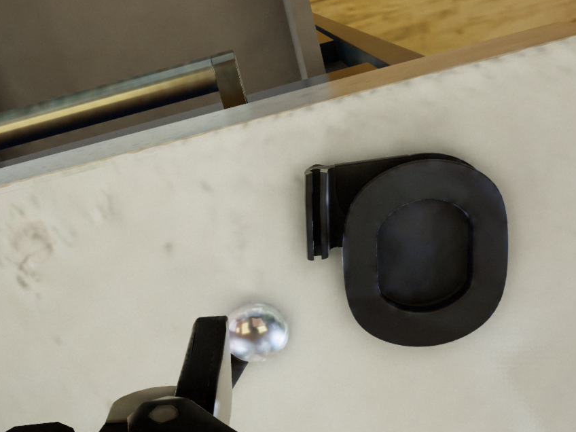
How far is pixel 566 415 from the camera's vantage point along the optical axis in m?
0.258

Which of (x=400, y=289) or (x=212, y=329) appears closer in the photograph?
(x=212, y=329)

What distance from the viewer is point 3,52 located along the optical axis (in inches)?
19.82

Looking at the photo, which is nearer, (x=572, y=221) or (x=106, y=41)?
(x=572, y=221)

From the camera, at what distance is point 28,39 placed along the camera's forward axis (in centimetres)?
50.2

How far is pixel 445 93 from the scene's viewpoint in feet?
0.709

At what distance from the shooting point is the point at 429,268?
0.223 meters

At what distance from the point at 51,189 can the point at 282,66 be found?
327 millimetres

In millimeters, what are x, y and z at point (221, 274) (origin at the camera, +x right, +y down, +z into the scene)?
(-23, 20, 231)

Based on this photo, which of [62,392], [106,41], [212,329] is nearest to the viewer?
[212,329]

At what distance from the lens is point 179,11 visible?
50.2 centimetres

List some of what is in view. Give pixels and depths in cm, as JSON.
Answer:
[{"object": "black rounded holder", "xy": [439, 265], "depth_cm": 22.3}]

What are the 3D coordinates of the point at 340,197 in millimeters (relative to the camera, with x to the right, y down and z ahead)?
(17, -6, 220)

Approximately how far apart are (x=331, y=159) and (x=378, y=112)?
0.021m

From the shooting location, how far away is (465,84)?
0.216m

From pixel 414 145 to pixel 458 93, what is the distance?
0.021m

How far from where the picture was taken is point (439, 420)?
0.838ft

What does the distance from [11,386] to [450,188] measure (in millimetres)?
166
